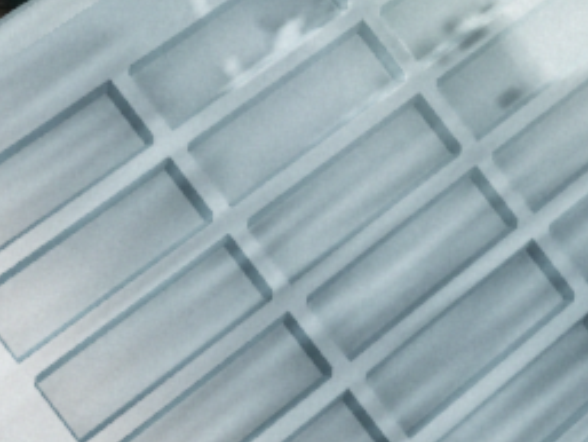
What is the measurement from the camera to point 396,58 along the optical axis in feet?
1.392

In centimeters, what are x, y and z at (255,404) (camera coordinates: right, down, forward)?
(-0.8, 4.0, 39.9)

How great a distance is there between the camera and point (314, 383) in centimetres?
40.3

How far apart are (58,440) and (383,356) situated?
0.244 ft

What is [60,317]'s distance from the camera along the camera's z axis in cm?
39.3

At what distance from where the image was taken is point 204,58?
1.365 feet

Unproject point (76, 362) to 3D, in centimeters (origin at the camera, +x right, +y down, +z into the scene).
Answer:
(-4.6, 3.0, 39.1)

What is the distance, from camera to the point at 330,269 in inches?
16.04

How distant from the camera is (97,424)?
1.278 feet

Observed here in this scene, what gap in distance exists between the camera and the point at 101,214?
0.401m

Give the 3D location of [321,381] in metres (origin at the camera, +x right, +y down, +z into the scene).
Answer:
(0.006, 0.035, 0.402)

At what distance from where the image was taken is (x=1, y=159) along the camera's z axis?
396 millimetres

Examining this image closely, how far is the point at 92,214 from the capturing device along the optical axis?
15.66 inches
